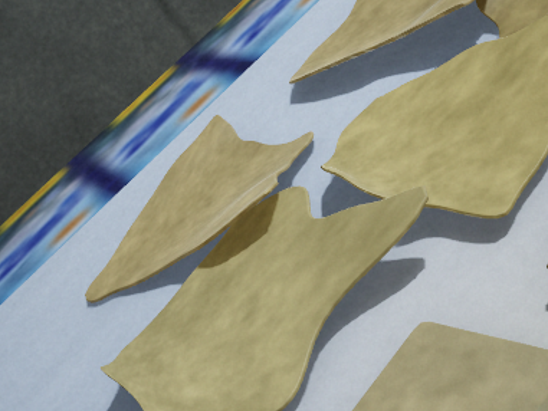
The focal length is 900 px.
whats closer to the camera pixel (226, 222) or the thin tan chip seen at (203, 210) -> pixel (226, 222)
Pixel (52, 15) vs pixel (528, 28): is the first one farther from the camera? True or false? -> true
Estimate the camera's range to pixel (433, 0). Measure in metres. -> 0.318 m
